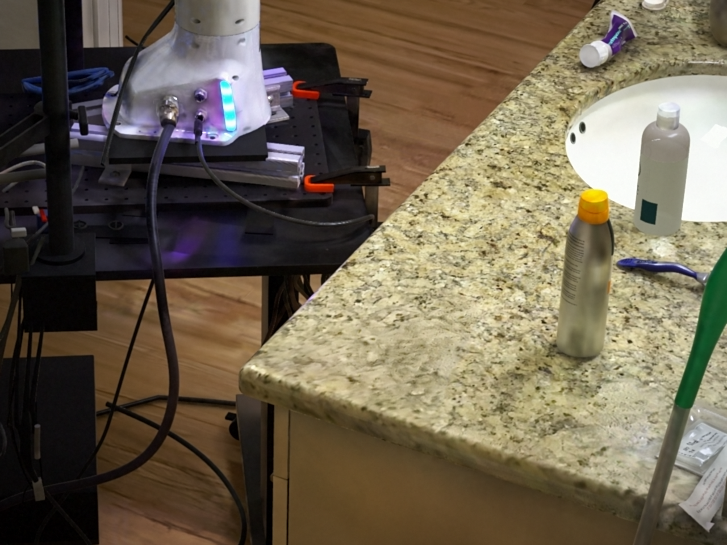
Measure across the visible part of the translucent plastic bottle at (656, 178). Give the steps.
Real size ≈ 5.6 cm
Edges: (637, 176), (686, 181)
Size in pixels = sqrt((686 - 637)^2 + (181 - 176)^2) = 49 px
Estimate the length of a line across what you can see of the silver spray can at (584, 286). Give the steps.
Real size ≈ 5.2 cm
Edges: (561, 284), (609, 289)
Size in pixels = sqrt((609 - 561)^2 + (289 - 284)^2) = 48 px
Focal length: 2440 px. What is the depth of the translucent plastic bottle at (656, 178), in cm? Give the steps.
Depth = focal length * real size / size in pixels = 2440 * 5.6 / 49 = 278.9 cm
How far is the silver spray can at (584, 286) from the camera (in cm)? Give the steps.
Depth = focal length * real size / size in pixels = 2440 * 5.2 / 48 = 264.3 cm
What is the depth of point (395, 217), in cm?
290.4
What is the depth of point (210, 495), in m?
3.798
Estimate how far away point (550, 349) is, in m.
2.679
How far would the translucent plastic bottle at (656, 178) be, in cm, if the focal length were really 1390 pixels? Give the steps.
Depth = focal length * real size / size in pixels = 1390 * 5.6 / 49 = 158.9 cm
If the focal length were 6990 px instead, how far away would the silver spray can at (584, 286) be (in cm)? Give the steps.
Depth = focal length * real size / size in pixels = 6990 * 5.2 / 48 = 757.2 cm
